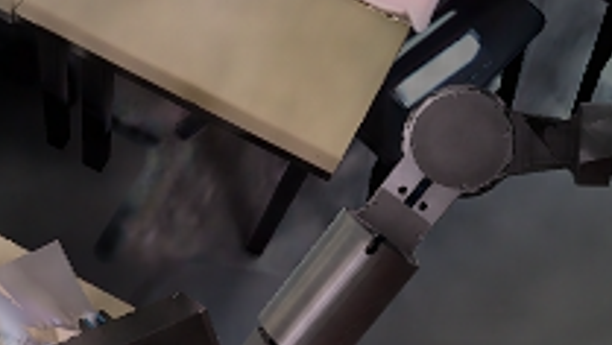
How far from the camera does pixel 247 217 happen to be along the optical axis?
6.174ft

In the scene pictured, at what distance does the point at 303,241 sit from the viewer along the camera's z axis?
1887 millimetres

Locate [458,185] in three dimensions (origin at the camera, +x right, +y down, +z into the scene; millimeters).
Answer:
(91, 8, 633)

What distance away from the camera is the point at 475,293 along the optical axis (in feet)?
6.295

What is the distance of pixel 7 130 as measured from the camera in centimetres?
184.8

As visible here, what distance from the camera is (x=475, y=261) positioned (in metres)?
1.941

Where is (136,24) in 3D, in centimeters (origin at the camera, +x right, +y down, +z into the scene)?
(-19.1, -16.6, 115.1)

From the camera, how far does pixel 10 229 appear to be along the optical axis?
1.785m

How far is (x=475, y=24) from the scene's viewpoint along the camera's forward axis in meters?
1.616

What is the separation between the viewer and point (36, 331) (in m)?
0.973

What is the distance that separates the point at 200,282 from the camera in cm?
182.2

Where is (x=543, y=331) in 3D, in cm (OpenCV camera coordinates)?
(43.0, 29.2, 191.9)
